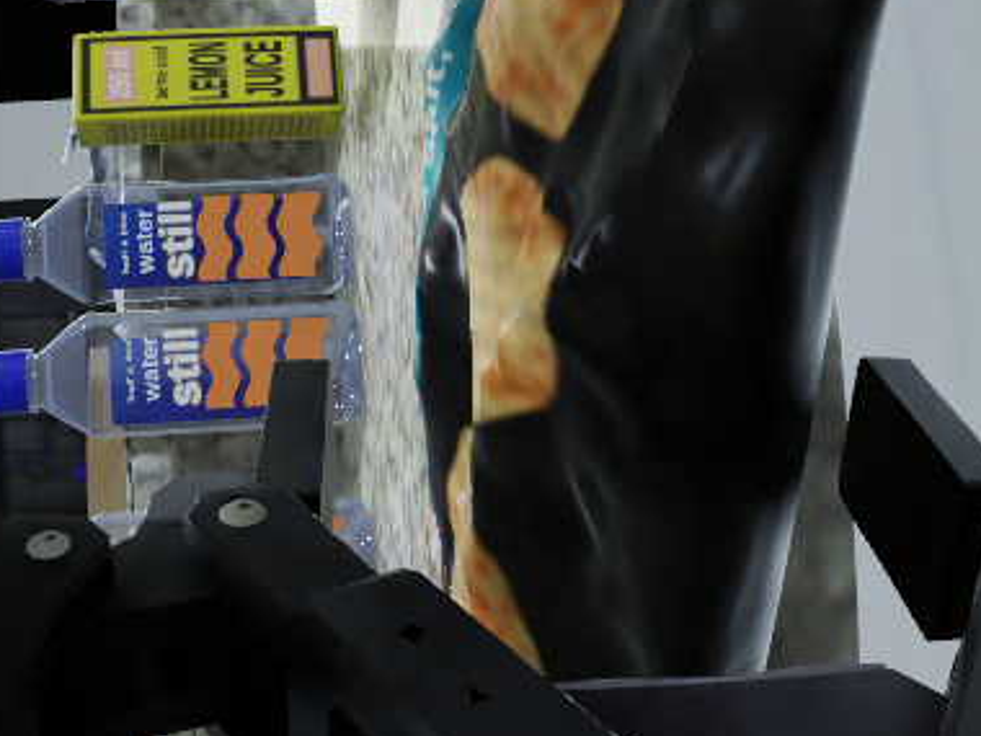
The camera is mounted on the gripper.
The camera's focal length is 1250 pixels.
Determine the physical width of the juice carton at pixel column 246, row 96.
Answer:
Approximately 0.058 meters
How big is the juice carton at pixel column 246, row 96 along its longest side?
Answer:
Approximately 0.136 meters
